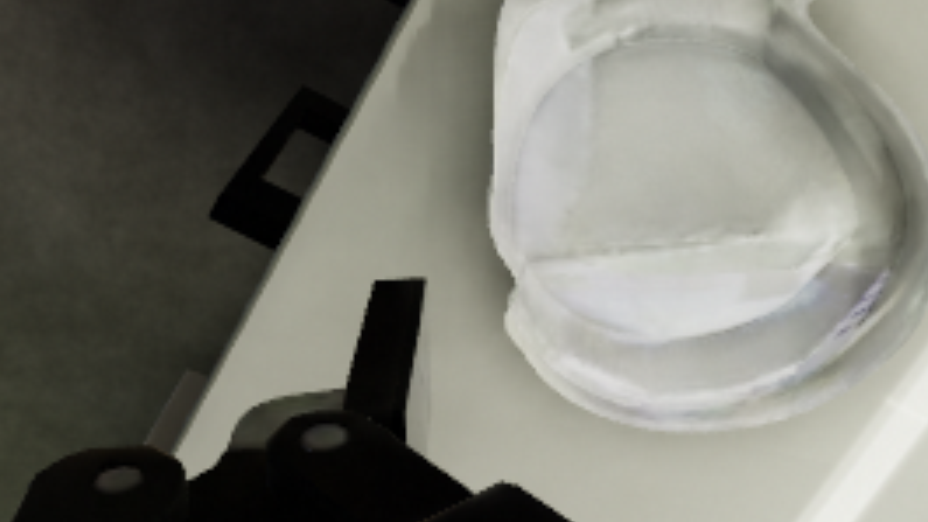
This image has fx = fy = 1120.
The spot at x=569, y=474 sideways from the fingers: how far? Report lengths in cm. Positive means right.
-1.9
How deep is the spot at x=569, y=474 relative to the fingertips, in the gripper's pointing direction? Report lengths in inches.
1.8
